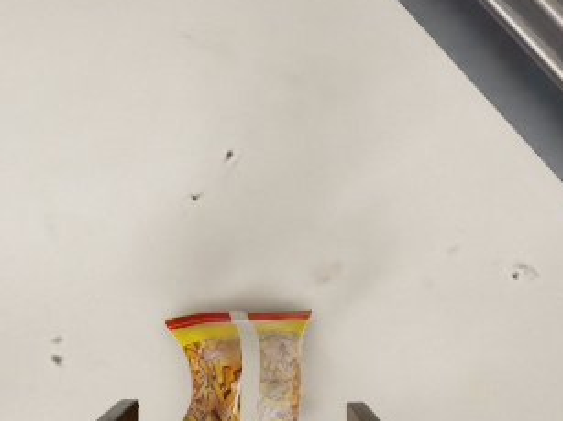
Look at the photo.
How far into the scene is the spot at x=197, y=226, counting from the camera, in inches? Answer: Around 8.9 in
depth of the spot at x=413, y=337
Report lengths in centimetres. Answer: Around 21.7 cm
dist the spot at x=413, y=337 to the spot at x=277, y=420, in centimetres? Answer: Around 10.0 cm
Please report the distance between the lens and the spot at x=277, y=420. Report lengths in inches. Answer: Around 6.5 in
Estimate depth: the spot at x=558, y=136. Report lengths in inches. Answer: Around 18.9 in
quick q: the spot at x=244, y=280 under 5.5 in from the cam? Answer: No
